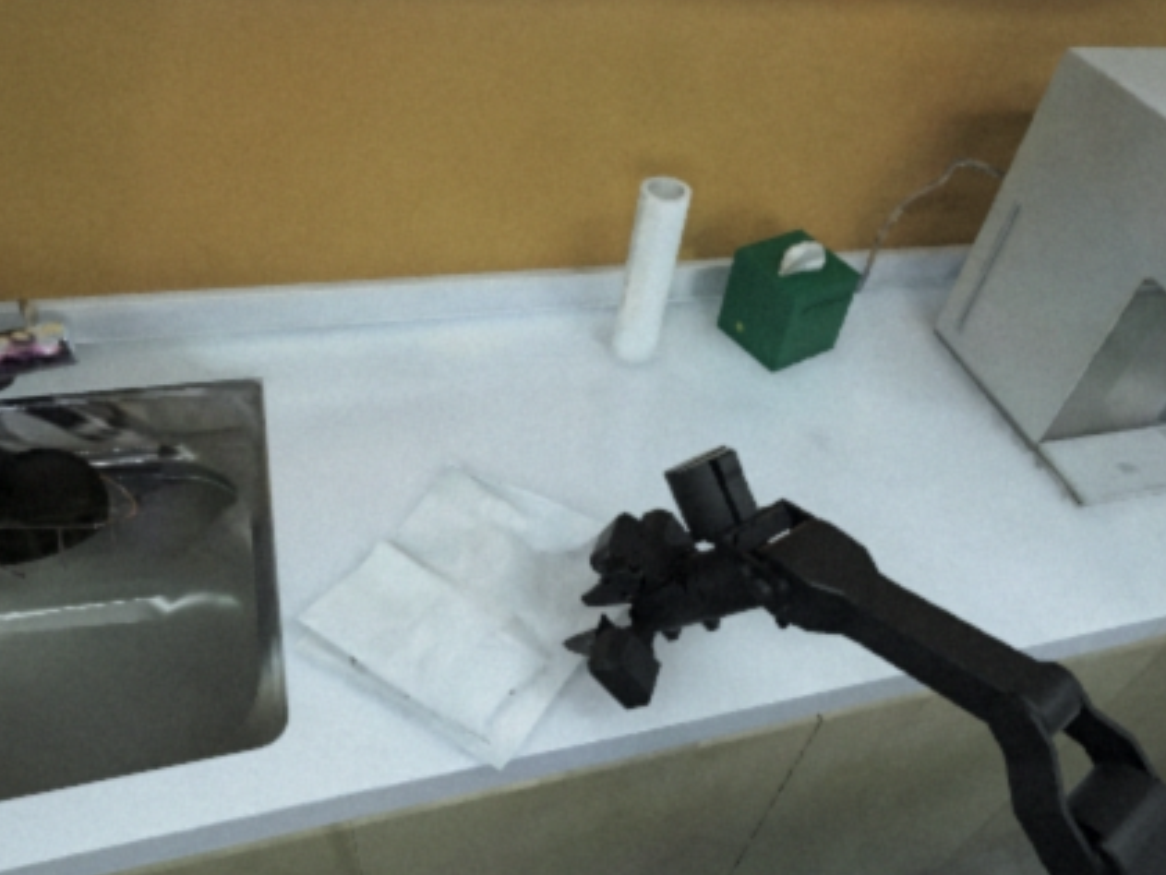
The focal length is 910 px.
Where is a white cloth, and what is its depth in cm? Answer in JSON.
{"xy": [497, 635], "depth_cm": 81.4}
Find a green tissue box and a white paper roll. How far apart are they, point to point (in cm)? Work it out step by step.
Green tissue box: pixel (787, 294), depth ≈ 107.4 cm
White paper roll: pixel (666, 231), depth ≈ 99.5 cm
Gap in the image plane ≈ 15.6 cm
Depth gap = 107.4 - 99.5 = 7.9 cm
Total distance = √(gap in the image plane² + depth gap²) = √(15.6² + 7.9²) = 17.5 cm
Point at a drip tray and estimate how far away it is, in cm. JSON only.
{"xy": [1139, 461], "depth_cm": 109.2}
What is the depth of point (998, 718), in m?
0.544
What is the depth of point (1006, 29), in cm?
109.0
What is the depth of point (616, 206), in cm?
111.3
